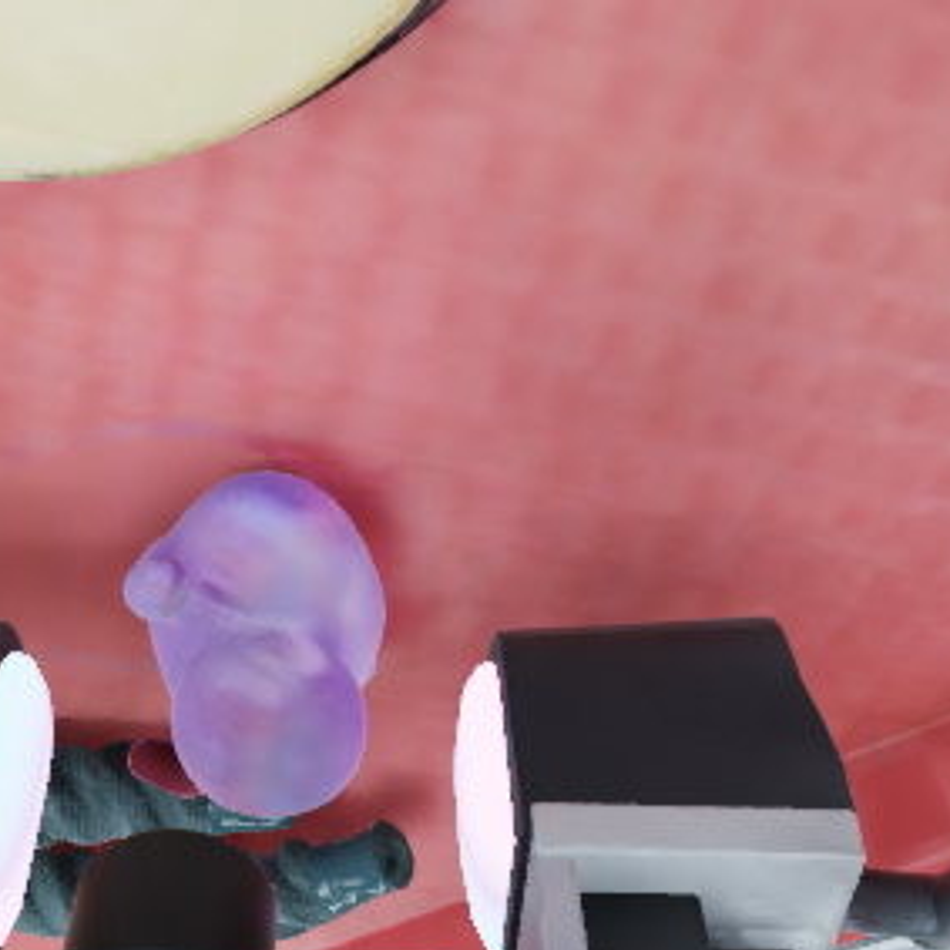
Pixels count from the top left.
<question>How far is it, along the gripper's heading, from the fingertips to point x=709, y=287?
[1] 0.030 m [2] 0.018 m</question>
<answer>2</answer>
<question>Point x=666, y=263 — how far ahead of the fingertips along the approach axis?</question>
<answer>0.018 m.</answer>
<question>What lateral offset do the fingertips have to make up to be aligned with point x=709, y=287?
[1] left: 0.045 m [2] right: 0.045 m</question>
<answer>2</answer>
<question>Do you know how far the fingertips are from point x=391, y=649?
[1] 0.011 m [2] 0.029 m [3] 0.007 m [4] 0.018 m</question>
<answer>2</answer>
<question>The gripper needs to line up with point x=666, y=263; what side-to-side move does that take?
[1] left: 0.041 m [2] right: 0.041 m</question>
<answer>2</answer>
